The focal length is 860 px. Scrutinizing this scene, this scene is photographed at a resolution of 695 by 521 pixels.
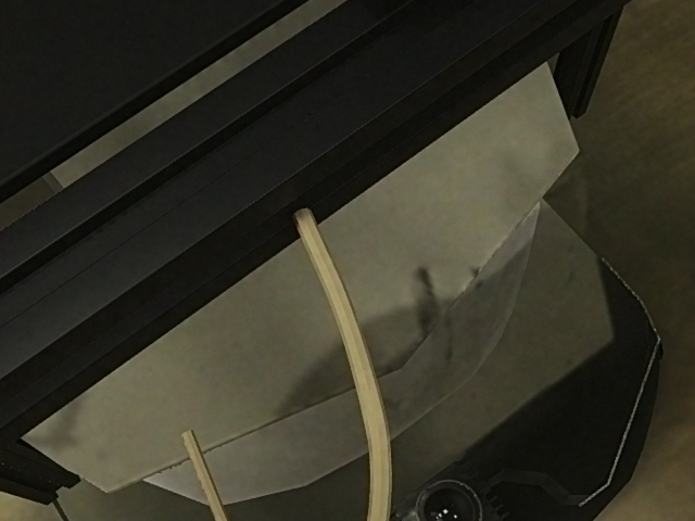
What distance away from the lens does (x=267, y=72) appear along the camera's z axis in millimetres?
195

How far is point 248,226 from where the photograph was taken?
0.19 m

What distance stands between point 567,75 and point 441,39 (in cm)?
48.7

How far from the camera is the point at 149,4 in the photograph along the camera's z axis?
0.20 metres

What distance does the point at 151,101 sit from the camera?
0.629ft

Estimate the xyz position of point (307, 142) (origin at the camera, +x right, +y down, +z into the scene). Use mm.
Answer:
(-9, -26, 187)

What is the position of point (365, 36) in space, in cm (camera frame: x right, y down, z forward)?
(0.4, -5.2, 19.9)

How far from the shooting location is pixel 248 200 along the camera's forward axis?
183 millimetres

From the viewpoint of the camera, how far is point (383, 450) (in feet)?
0.57

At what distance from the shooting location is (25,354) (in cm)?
17.2

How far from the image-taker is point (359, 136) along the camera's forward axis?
190 millimetres

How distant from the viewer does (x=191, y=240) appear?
180 mm

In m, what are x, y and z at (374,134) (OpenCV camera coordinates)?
(0.006, -0.029, 0.194)
